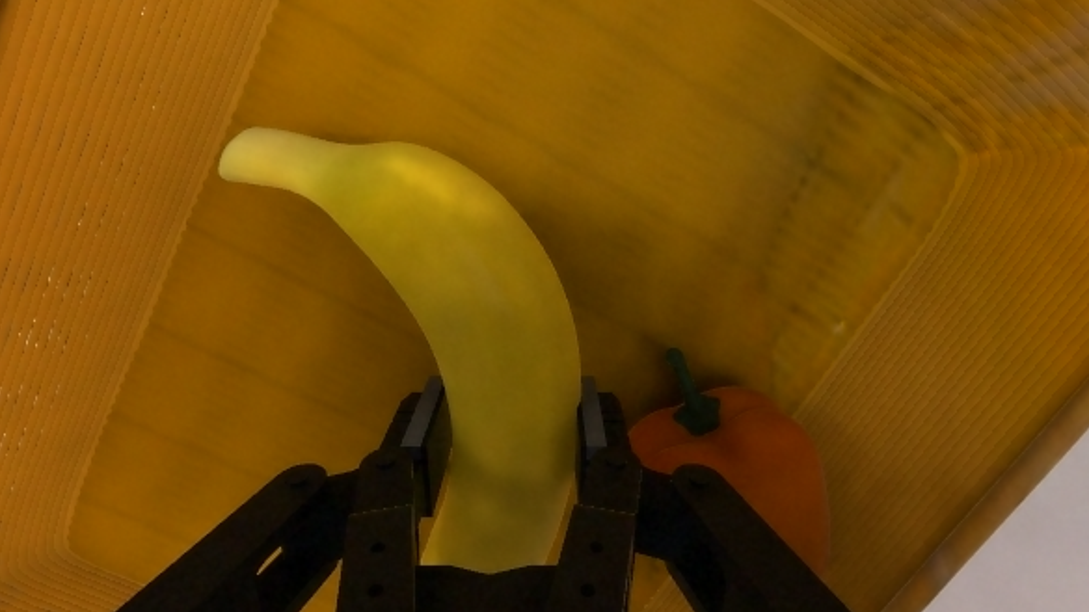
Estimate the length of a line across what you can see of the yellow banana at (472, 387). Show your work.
Real size ≈ 12.2 cm
Edge pixels: (347, 145), (552, 542)
Size in the image = sqrt((552 - 347)^2 + (542 - 145)^2) = 447 px
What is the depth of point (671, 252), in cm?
21.3
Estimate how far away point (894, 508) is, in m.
0.198
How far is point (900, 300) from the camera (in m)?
0.216
